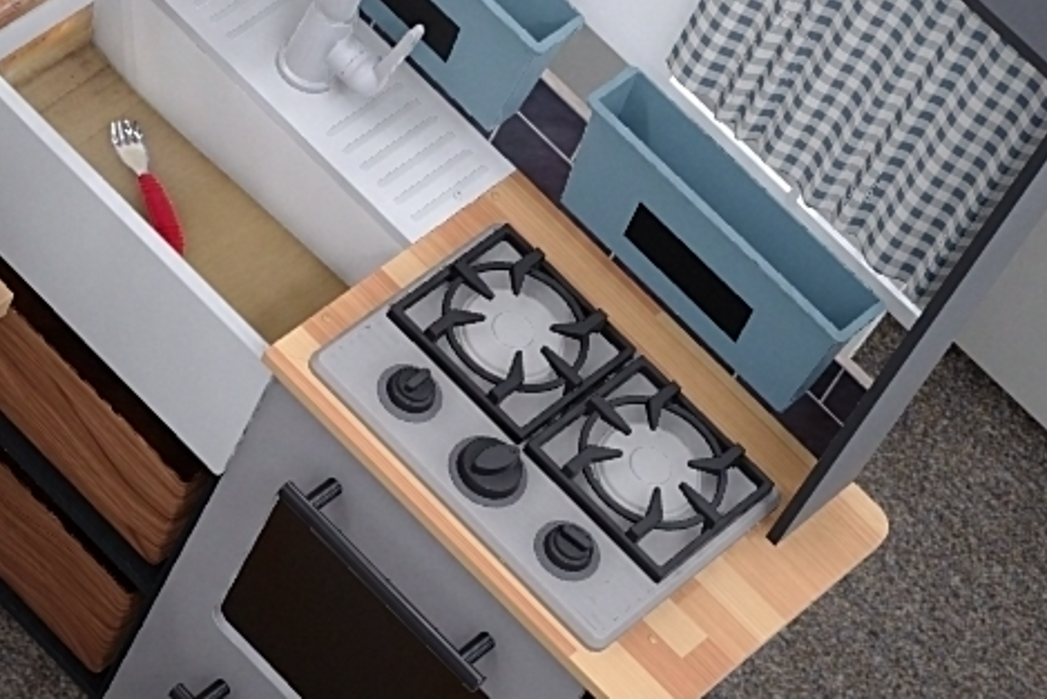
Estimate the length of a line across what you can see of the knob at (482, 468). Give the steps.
True size ≈ 4.8 cm
Endpoints: (455, 468), (522, 468)
Apparent size = 522 − 455 = 67 px
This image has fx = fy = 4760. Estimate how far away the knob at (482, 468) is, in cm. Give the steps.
Distance from the camera = focal length × true size / apparent size = 4760 × 4.8 / 67 = 341.0 cm
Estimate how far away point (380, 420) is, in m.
3.362
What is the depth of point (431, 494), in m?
3.351
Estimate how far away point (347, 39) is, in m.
3.506
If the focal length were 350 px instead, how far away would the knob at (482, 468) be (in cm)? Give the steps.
Distance from the camera = focal length × true size / apparent size = 350 × 4.8 / 67 = 25.1 cm
